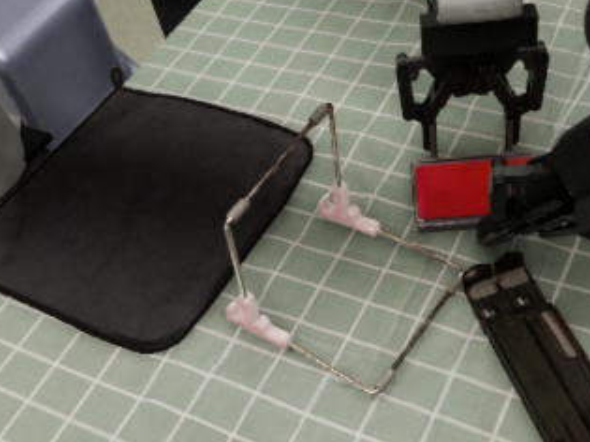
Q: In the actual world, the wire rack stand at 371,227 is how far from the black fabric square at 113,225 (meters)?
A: 0.268 meters
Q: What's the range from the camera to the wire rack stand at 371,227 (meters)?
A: 0.695 meters
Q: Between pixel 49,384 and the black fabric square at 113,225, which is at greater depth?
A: the black fabric square at 113,225
